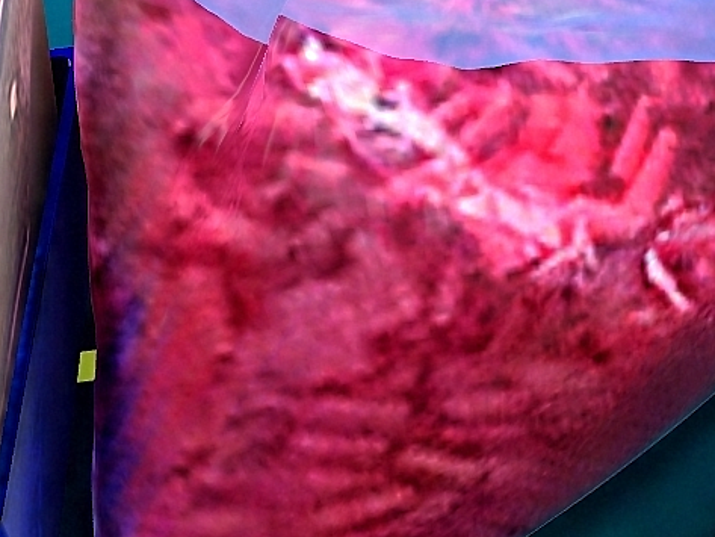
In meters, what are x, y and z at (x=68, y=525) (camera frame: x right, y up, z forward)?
(-0.072, -0.064, 0.456)

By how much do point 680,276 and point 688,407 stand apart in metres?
0.042

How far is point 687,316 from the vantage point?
41.1 cm

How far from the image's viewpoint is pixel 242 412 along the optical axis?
38.7cm

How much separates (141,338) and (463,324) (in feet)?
0.222

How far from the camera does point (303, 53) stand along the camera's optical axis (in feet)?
1.216

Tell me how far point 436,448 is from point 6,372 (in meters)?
0.097

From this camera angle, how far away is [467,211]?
0.379 metres

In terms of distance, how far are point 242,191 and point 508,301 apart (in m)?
0.061

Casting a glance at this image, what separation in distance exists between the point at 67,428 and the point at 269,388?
0.309ft

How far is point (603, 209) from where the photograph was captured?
38.7 cm

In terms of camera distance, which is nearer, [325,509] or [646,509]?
[325,509]

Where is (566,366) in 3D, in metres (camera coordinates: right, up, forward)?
(0.045, -0.021, 0.398)

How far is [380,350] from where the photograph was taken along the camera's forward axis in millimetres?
380

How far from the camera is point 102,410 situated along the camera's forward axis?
387 millimetres

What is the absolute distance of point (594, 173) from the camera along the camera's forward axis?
0.385 m

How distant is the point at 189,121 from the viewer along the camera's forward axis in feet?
1.255

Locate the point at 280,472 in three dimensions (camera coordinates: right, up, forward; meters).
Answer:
(-0.017, -0.044, 0.390)

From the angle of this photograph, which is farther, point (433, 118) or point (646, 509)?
point (646, 509)

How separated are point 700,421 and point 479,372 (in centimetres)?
8.8
